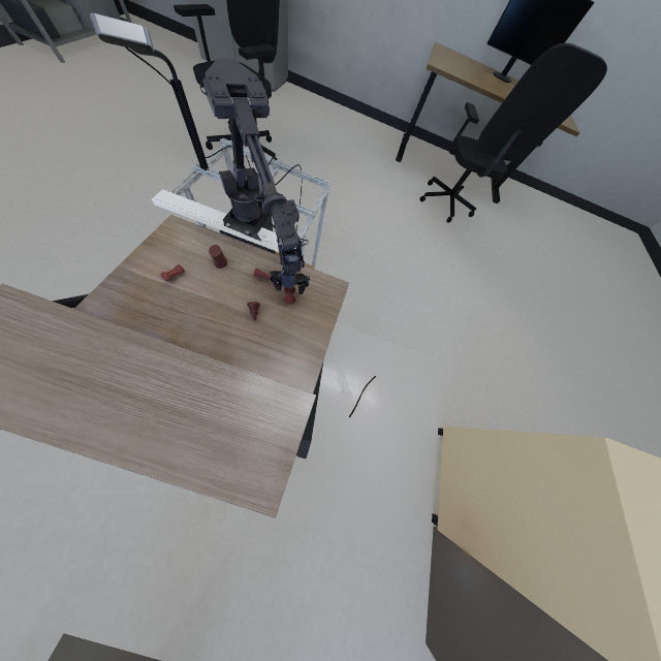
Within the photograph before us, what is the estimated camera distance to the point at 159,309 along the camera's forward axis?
542 millimetres

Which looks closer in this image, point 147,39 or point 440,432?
point 147,39

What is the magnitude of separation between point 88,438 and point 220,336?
0.941ft

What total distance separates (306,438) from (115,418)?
12.69 inches

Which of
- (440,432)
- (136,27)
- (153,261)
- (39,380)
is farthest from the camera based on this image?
(440,432)

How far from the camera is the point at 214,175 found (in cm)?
78.7

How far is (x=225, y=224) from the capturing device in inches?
27.34

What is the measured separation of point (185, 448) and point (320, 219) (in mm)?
1079

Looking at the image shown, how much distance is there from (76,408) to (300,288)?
46.2 centimetres

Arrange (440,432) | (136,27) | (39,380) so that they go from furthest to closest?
(440,432) > (136,27) > (39,380)

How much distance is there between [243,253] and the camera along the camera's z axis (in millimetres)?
660

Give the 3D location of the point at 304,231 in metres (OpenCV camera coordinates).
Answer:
(-0.102, -0.382, 0.785)

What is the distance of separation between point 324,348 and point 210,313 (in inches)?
13.17

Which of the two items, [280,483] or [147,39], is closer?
[280,483]

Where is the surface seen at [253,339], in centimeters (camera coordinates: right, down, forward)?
(-21.2, 2.4, 55.9)

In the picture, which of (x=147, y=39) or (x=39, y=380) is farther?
(x=147, y=39)

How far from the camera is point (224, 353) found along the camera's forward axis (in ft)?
1.740

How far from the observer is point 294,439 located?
1.229 feet

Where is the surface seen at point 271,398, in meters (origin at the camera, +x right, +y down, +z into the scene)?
(-0.115, 0.131, 0.394)

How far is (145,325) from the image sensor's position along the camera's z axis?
51.9 cm

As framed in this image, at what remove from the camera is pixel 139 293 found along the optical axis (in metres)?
0.548

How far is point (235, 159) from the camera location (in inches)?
20.68

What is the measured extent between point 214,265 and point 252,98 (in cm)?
40.0
